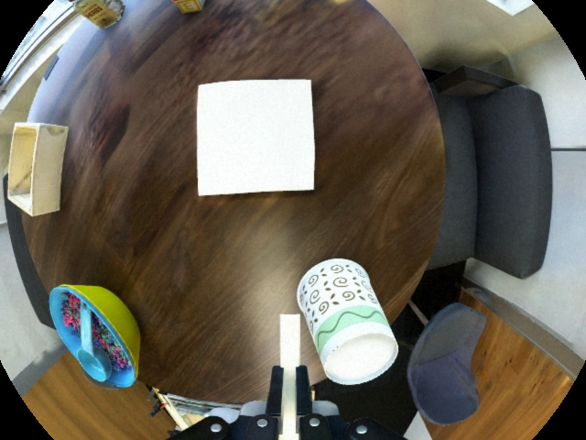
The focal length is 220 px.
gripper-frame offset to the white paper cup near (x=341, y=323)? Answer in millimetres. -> Approximately 38 millimeters to the right, 10 millimeters up and 43 millimeters forward.
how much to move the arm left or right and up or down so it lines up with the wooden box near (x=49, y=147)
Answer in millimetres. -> Translate 345 millimeters to the left and 188 millimeters up.
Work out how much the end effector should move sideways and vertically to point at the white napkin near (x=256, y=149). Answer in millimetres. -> 35 millimeters to the left and 151 millimeters up, then it's aligned.
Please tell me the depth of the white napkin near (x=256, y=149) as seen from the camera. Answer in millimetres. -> About 215 millimeters.
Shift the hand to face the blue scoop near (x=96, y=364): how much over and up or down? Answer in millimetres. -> Move 309 millimeters to the left and 145 millimeters down to align with the blue scoop near (x=96, y=364).
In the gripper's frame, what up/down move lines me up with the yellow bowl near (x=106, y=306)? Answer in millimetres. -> The up/down move of the end effector in its own frame that lines it up with the yellow bowl near (x=106, y=306) is 26 millimeters down.
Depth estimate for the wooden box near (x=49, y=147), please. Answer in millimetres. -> Around 169 millimeters.
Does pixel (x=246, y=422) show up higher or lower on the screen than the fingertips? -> Pixel (x=246, y=422) is lower in the image.
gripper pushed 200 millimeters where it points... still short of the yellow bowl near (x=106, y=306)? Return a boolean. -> false
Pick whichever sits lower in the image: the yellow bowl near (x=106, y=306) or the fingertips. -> The fingertips are lower in the image.
